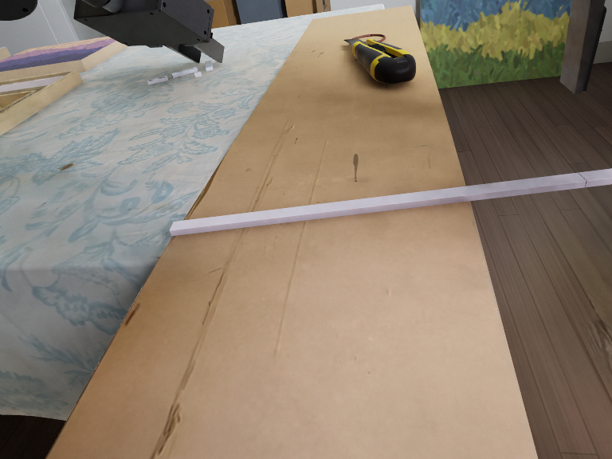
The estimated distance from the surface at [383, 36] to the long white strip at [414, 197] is 44 cm.
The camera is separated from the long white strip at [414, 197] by 26 cm.
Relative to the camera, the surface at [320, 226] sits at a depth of 26 cm.
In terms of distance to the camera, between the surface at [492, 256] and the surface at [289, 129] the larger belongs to the surface at [492, 256].
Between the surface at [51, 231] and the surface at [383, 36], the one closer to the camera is the surface at [51, 231].
